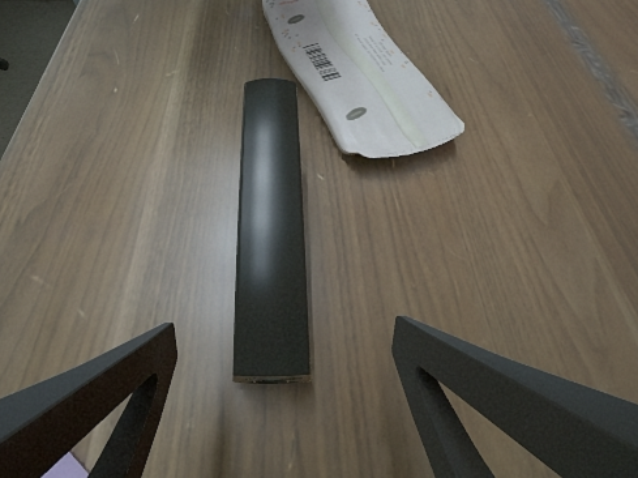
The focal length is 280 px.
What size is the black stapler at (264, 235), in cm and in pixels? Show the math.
Actual size ≈ 14.3 cm
Edges: (257, 79), (272, 383)
Size in the image = √((272 − 257)² + (383 − 79)²) = 304 px
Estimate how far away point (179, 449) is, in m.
0.131
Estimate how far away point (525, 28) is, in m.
0.259
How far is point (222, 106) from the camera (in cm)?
21.8
